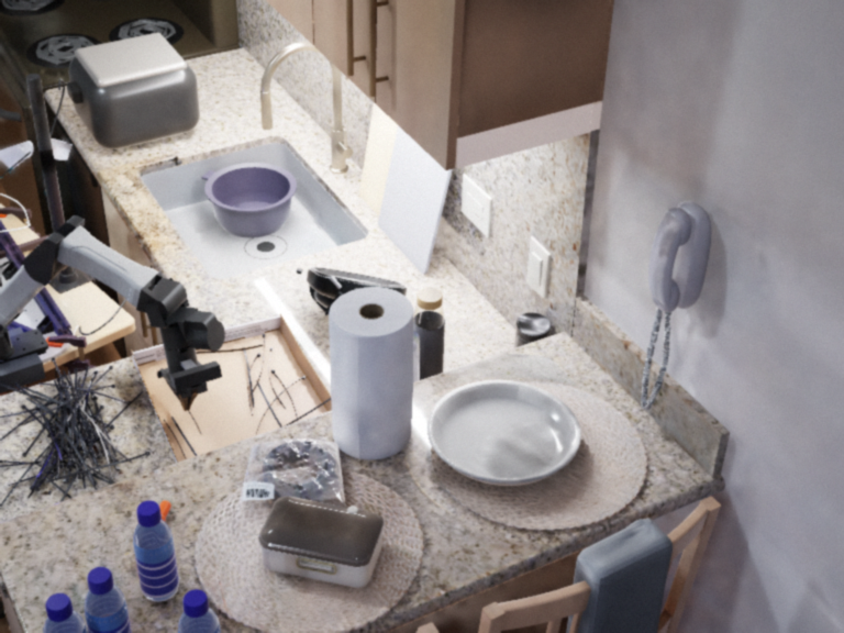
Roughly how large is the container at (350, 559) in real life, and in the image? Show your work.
Physical size: about 19.5 cm
Edge pixels: (262, 528), (380, 552)
Size in pixels = sqrt((380 - 262)^2 + (552 - 528)^2) = 120 px
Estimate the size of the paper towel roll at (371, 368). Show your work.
Physical size: about 31.6 cm
Edge pixels: (371, 287), (371, 460)
Size in pixels = 460 - 287 = 173 px
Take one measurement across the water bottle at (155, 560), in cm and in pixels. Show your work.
Physical size: about 6.1 cm
Edge pixels: (136, 563), (175, 558)
Size in pixels = sqrt((175 - 136)^2 + (563 - 558)^2) = 39 px
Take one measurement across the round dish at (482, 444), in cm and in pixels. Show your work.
Physical size: about 27.8 cm
Edge pixels: (427, 432), (581, 432)
Size in pixels = 581 - 427 = 154 px
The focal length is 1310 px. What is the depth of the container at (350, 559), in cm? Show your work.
Distance from the camera = focal length * physical size / size in pixels = 1310 * 19.5 / 120 = 212.9 cm
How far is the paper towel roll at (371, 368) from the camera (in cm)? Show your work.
Distance from the camera = focal length * physical size / size in pixels = 1310 * 31.6 / 173 = 239.3 cm
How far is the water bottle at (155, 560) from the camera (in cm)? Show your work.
Distance from the camera = focal length * physical size / size in pixels = 1310 * 6.1 / 39 = 204.9 cm
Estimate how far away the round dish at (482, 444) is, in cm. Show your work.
Distance from the camera = focal length * physical size / size in pixels = 1310 * 27.8 / 154 = 236.5 cm
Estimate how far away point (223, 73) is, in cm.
379.4
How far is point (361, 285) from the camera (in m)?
2.73
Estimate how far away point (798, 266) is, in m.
2.01
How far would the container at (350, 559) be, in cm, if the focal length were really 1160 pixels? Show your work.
Distance from the camera = focal length * physical size / size in pixels = 1160 * 19.5 / 120 = 188.5 cm
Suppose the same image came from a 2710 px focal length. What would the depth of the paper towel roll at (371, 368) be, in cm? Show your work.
Distance from the camera = focal length * physical size / size in pixels = 2710 * 31.6 / 173 = 495.0 cm
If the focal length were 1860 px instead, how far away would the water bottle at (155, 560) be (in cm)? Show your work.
Distance from the camera = focal length * physical size / size in pixels = 1860 * 6.1 / 39 = 290.9 cm
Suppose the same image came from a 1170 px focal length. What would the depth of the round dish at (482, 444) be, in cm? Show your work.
Distance from the camera = focal length * physical size / size in pixels = 1170 * 27.8 / 154 = 211.2 cm
